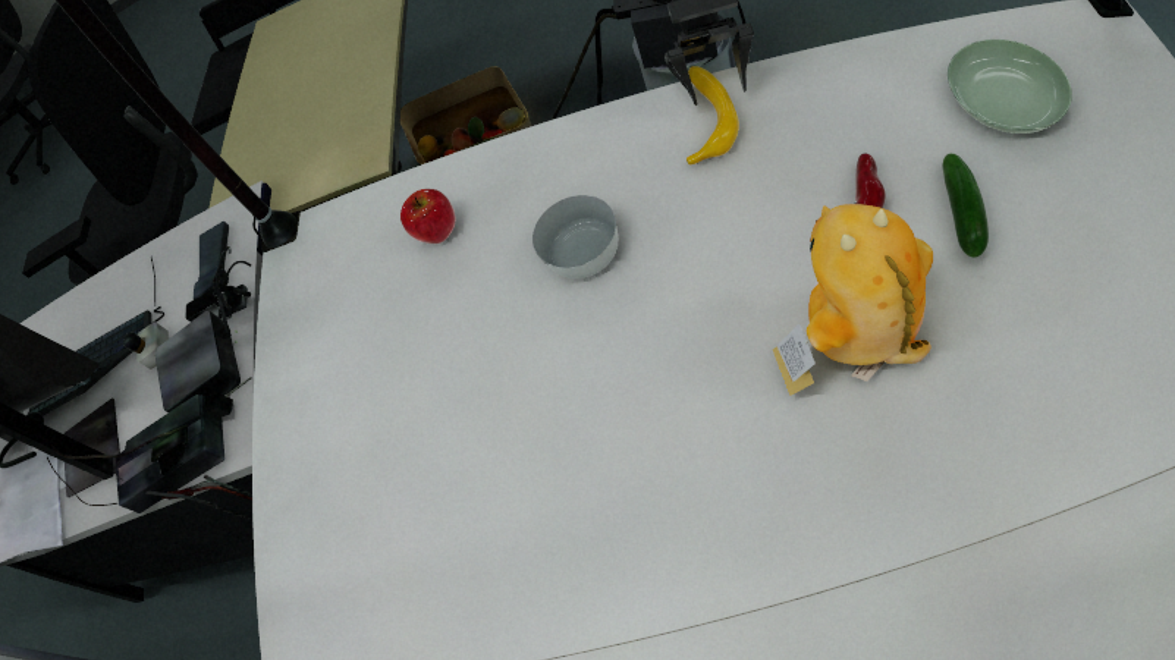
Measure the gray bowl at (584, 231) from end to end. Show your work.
Real size: about 11.8 cm
Edge pixels: (548, 265), (608, 205)
Size in pixels = sqrt((608 - 548)^2 + (265 - 205)^2) = 85 px
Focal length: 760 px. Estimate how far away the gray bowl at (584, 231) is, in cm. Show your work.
Distance = focal length * real size / size in pixels = 760 * 11.8 / 85 = 105.5 cm
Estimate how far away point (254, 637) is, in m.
1.641
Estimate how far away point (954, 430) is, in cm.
86.0
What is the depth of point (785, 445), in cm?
88.4
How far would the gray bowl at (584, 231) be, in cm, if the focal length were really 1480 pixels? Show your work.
Distance = focal length * real size / size in pixels = 1480 * 11.8 / 85 = 205.5 cm
